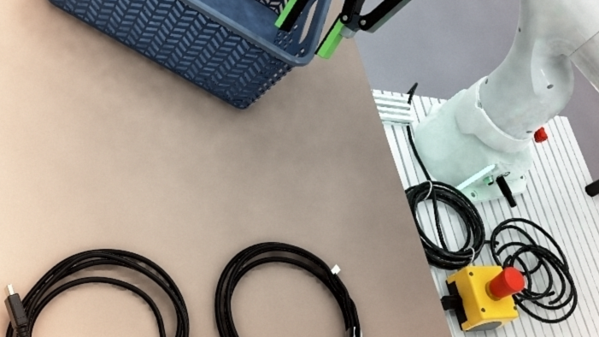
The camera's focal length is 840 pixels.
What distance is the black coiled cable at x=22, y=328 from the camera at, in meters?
0.720 meters
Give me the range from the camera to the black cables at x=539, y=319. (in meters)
1.223 meters
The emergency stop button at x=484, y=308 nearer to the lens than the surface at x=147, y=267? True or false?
false
